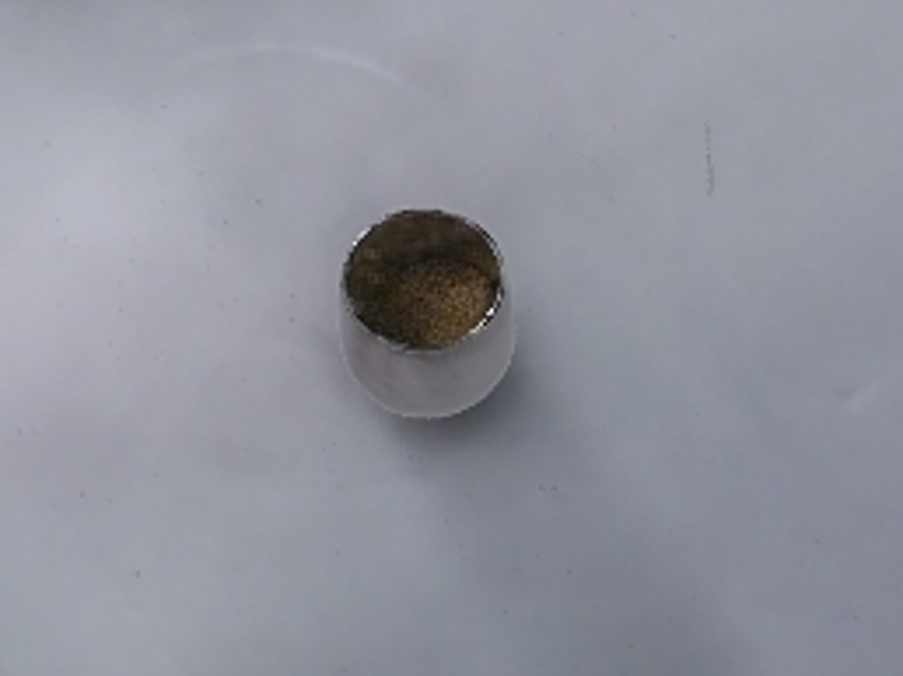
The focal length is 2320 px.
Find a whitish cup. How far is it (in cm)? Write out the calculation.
Location: (414, 390)
Edges: (425, 206), (425, 415)
Span in pixels = 415 - 206 = 209 px
True span ≈ 8.8 cm
Distance = focal length * true span / span in pixels = 2320 * 8.8 / 209 = 97.7 cm
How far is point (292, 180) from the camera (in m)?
1.069
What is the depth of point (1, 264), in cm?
105.5
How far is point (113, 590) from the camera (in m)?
0.975
